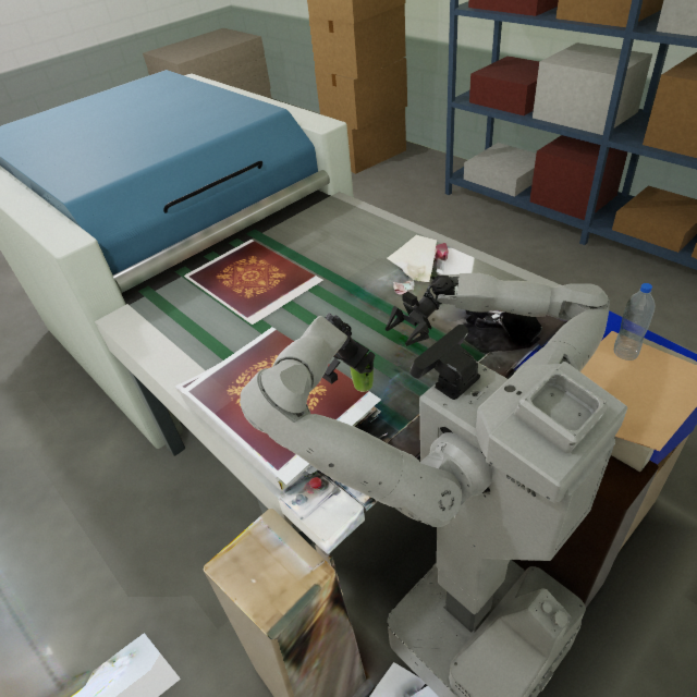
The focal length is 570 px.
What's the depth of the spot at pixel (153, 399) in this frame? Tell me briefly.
It's roughly 2.66 m from the lens.
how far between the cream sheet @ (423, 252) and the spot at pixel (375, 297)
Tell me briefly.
Close to 0.36 m.
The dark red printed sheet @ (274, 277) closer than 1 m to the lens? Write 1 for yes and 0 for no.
0
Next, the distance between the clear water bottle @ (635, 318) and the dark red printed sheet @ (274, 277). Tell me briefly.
Around 1.44 m, point to point.
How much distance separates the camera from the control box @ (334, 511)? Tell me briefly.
I'd estimate 1.62 m.
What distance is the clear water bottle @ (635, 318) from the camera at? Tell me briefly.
It's about 1.79 m away.
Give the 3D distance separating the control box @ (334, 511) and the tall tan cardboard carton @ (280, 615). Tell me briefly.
Best guess: 0.30 m.
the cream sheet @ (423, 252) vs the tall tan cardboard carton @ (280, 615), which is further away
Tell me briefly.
My answer is the cream sheet.
